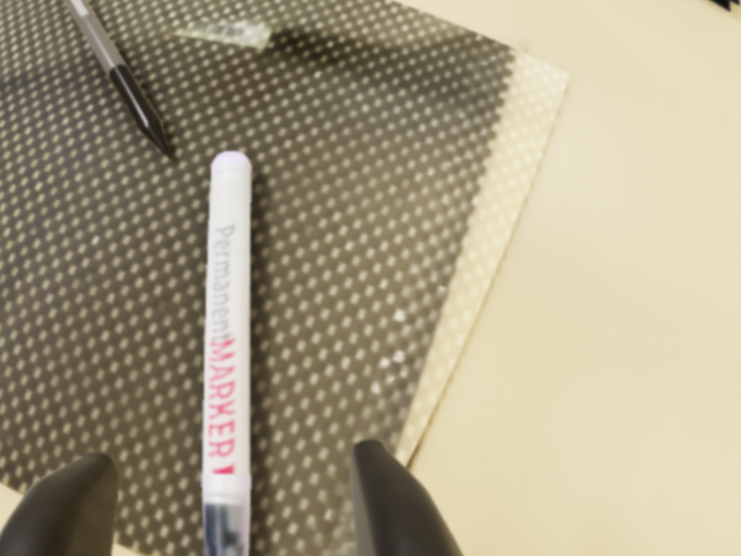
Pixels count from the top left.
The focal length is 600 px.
| closest to claw, the surface at (4, 266) or the surface at (367, 366) | surface at (367, 366) |
| forward distance from the jaw tips along the tool axis to the white marker near (225, 241) (cm) | 11.4 |
| sideways alignment to the white marker near (225, 241) (cm; count right as positive) | -1.2 |
